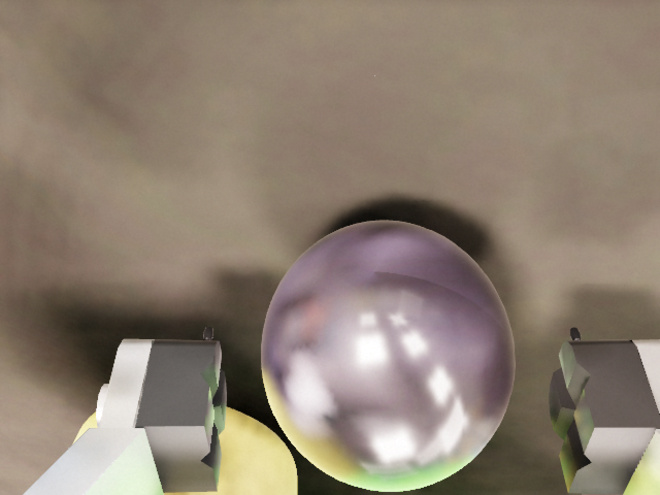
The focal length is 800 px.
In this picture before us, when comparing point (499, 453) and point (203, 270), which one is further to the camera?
point (499, 453)

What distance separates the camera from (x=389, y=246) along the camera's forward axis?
10.7 cm

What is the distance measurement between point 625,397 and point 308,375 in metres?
0.04

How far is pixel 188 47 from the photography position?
108 millimetres

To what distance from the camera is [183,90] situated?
0.376ft

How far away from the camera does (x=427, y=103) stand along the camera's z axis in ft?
0.36

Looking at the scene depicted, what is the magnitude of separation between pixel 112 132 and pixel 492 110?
0.190 feet

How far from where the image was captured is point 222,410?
4.92 inches

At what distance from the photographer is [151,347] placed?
118mm

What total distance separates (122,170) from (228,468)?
0.08m

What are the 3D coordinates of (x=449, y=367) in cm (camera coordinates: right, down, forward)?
(1.6, 1.6, 10.5)

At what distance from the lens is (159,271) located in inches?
6.03

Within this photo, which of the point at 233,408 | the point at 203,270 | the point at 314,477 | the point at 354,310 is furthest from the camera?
the point at 314,477

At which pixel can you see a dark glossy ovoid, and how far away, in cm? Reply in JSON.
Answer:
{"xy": [401, 341], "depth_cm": 10.2}

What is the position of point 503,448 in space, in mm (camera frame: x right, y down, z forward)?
(43, 49, 196)

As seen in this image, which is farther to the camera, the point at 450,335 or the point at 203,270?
the point at 203,270

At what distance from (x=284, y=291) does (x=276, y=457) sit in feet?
0.29

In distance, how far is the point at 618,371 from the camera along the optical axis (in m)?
0.11
